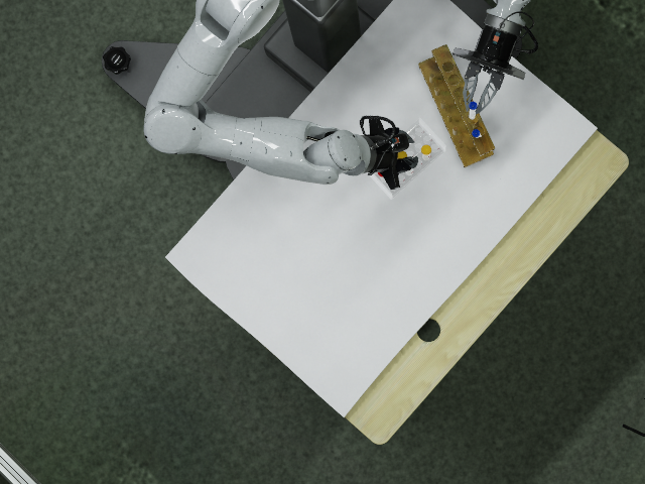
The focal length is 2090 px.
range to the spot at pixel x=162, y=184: 4.98 metres
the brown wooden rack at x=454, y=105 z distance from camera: 4.34 metres
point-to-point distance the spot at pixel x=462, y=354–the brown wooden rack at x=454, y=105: 0.52 metres
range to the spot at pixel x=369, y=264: 4.32 metres
